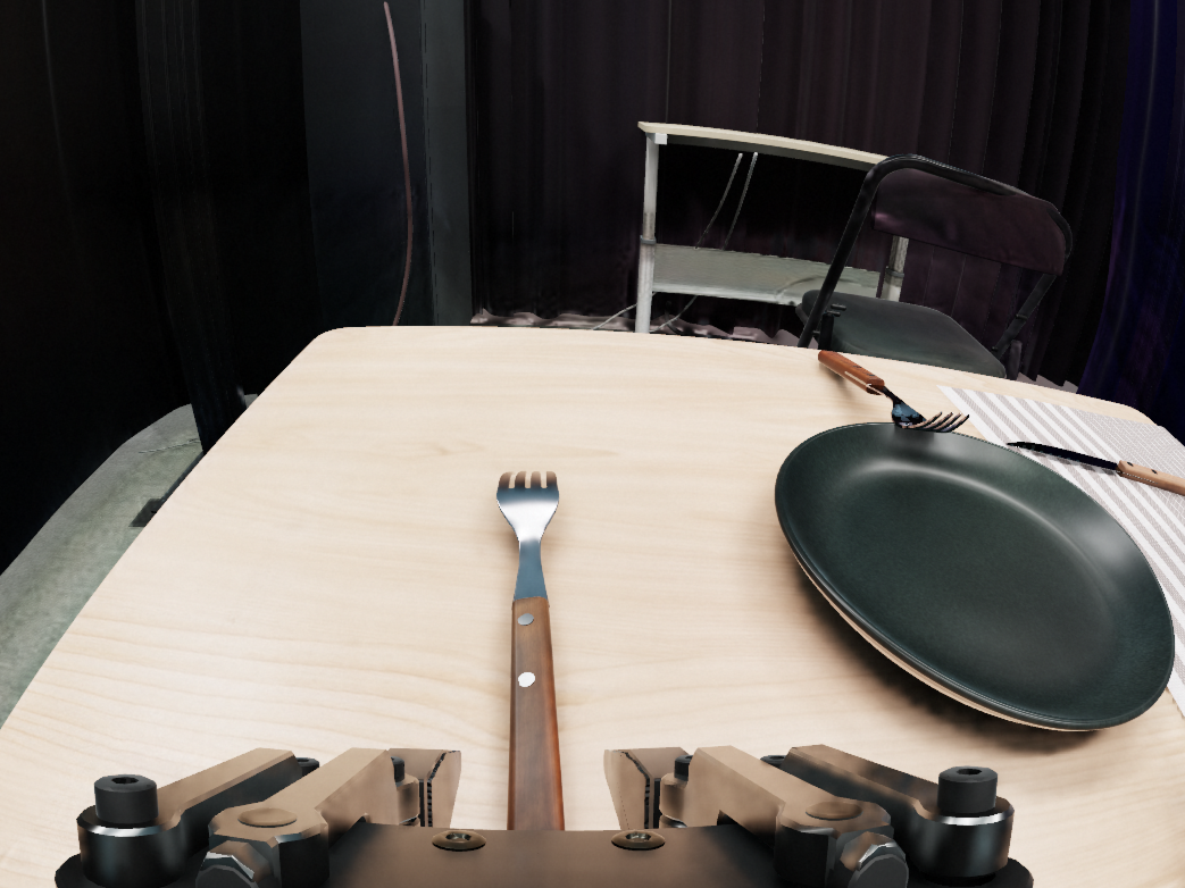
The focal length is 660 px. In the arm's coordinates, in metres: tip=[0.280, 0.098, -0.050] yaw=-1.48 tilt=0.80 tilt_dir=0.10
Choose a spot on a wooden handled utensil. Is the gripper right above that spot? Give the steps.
Wooden handled utensil: at (535, 714)
Where the gripper would land: (531, 803)
Error right in the image: about 0.001 m
Error up in the image: about 0.030 m
Image right, in the arm's axes = (cos(yaw), sin(yaw)) = (cos(-1.48), sin(-1.48)) = (0.091, -0.996)
Image up, in the arm's axes = (-sin(yaw), cos(yaw)) = (0.996, 0.091)
Move = error right * image right + error up * image up = 0.001 * (0.091, -0.996) + 0.030 * (0.996, 0.091) = (0.030, 0.002) m
Goal = tip + move = (0.280, 0.098) + (0.030, 0.002) = (0.310, 0.100) m
Length of the move = sqrt(0.030^2 + 0.002^2) = 0.030 m
Lined up (within 0.02 m)? 0.030 >= 0.02, so no
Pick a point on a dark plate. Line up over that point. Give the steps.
Dark plate: at (881, 511)
Where the gripper would land: (531, 803)
Error right in the image: about 0.172 m
Error up in the image: about 0.145 m
Image right, in the arm's axes = (cos(yaw), sin(yaw)) = (cos(-1.48), sin(-1.48)) = (0.091, -0.996)
Image up, in the arm's axes = (-sin(yaw), cos(yaw)) = (0.996, 0.091)
Move = error right * image right + error up * image up = 0.172 * (0.091, -0.996) + 0.145 * (0.996, 0.091) = (0.160, -0.158) m
Goal = tip + move = (0.280, 0.098) + (0.160, -0.158) = (0.440, -0.060) m
Length of the move = sqrt(0.160^2 + (-0.158)^2) = 0.225 m
Lined up before moving (within 0.02 m)? 0.225 >= 0.02, so no
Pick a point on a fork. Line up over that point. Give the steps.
Fork: at (909, 421)
Where the gripper would land: (531, 803)
Error right in the image: about 0.214 m
Error up in the image: about 0.204 m
Image right, in the arm's axes = (cos(yaw), sin(yaw)) = (cos(-1.48), sin(-1.48)) = (0.091, -0.996)
Image up, in the arm's axes = (-sin(yaw), cos(yaw)) = (0.996, 0.091)
Move = error right * image right + error up * image up = 0.214 * (0.091, -0.996) + 0.204 * (0.996, 0.091) = (0.223, -0.195) m
Goal = tip + move = (0.280, 0.098) + (0.223, -0.195) = (0.503, -0.097) m
Length of the move = sqrt(0.223^2 + (-0.195)^2) = 0.296 m
Lined up before moving (within 0.02 m)? 0.296 >= 0.02, so no
